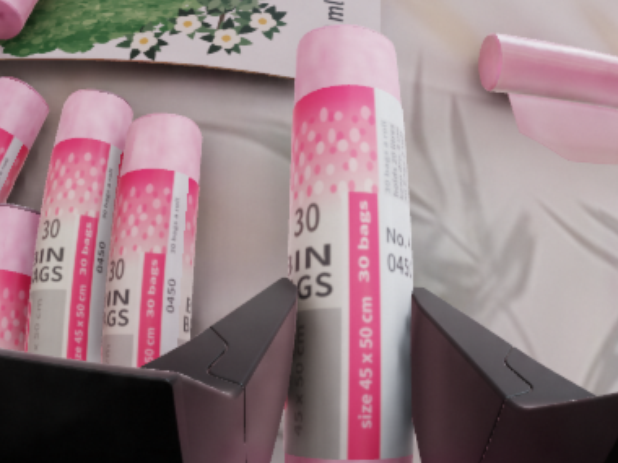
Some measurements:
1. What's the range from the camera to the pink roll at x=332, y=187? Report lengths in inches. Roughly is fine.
4 inches
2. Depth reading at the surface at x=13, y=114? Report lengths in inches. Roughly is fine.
6 inches
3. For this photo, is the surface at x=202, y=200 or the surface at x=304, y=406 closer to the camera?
The surface at x=304, y=406
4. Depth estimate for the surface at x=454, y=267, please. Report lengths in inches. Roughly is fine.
7 inches
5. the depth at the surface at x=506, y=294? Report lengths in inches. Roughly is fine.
7 inches
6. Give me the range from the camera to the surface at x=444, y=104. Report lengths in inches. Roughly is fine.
7 inches
